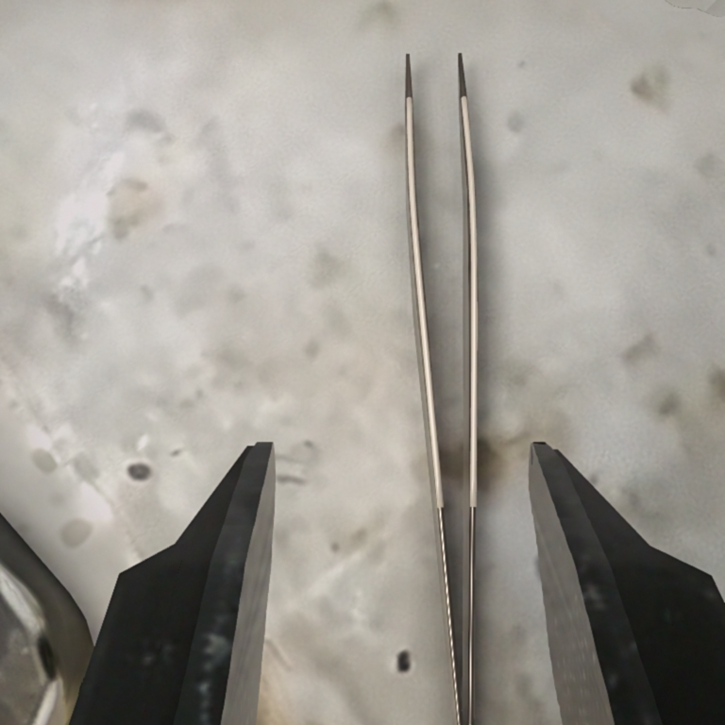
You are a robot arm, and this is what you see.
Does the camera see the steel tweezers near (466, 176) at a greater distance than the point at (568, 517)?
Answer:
yes
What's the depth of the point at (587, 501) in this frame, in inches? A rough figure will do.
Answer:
Looks like 4 in.
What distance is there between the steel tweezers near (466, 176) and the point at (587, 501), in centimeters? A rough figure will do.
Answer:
9 cm or so.
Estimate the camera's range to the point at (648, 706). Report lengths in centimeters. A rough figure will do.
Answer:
Approximately 8 cm.
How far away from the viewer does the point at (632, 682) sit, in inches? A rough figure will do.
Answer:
3 in, roughly.
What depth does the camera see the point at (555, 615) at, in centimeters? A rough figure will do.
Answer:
10 cm or so.
